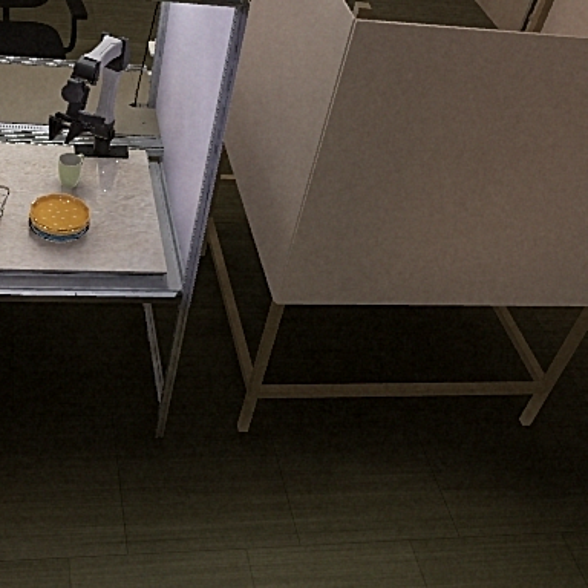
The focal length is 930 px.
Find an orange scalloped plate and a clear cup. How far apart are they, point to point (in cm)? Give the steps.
Orange scalloped plate: pixel (62, 213), depth: about 304.7 cm
Clear cup: pixel (107, 173), depth: about 320.0 cm
Gap in the image plane: about 20.3 cm
Depth gap = 320.0 - 304.7 = 15.3 cm
Distance = sqrt(gap in the image plane^2 + depth gap^2) = sqrt(20.3^2 + 15.3^2) = 25.4 cm
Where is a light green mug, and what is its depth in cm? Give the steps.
Position in the image: (66, 166)
Edge pixels: (71, 153), (71, 188)
Apparent size = 188 - 153 = 35 px
Actual size: about 12.4 cm
Depth = focal length * actual size / apparent size = 930 * 12.4 / 35 = 329.5 cm
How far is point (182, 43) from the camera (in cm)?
319.1
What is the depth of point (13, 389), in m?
3.525
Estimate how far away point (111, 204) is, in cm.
321.7
